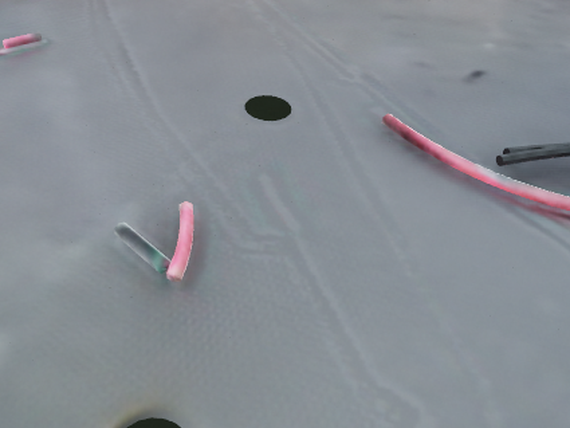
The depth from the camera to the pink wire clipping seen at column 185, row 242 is 3.1 inches.
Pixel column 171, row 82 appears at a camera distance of 4.5 inches.
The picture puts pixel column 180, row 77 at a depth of 4.6 inches.
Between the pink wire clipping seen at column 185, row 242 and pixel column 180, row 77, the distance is 1.9 inches.
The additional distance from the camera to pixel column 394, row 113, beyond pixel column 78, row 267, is 1.4 inches.
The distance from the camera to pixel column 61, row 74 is 4.4 inches.
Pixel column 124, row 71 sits 4.5 inches from the camera.
